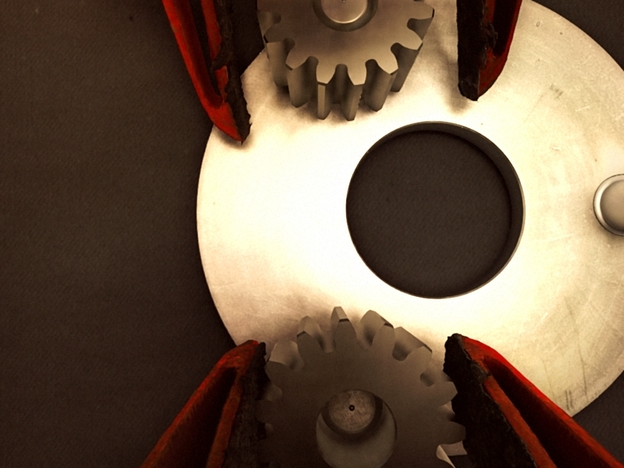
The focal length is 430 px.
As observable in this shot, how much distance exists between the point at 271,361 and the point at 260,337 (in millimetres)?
39

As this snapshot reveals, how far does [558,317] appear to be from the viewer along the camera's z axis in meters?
0.12

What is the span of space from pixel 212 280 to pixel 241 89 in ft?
0.18

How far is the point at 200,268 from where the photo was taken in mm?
130

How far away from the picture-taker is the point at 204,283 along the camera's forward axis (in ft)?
0.42

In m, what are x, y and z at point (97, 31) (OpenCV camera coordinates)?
(-0.068, -0.064, 0.135)

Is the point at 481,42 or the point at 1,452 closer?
the point at 481,42

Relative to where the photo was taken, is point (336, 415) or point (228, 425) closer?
point (228, 425)

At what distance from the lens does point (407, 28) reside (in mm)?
100

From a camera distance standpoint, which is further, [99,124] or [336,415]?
[99,124]

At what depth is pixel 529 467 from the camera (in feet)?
0.20

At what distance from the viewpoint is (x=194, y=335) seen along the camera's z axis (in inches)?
5.06

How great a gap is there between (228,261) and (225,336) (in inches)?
0.94

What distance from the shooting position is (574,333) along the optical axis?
119 millimetres

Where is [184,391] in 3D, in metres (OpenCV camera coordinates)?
(-0.038, 0.047, 0.127)

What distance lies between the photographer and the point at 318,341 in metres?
0.08

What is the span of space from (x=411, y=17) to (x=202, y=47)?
6.8 centimetres
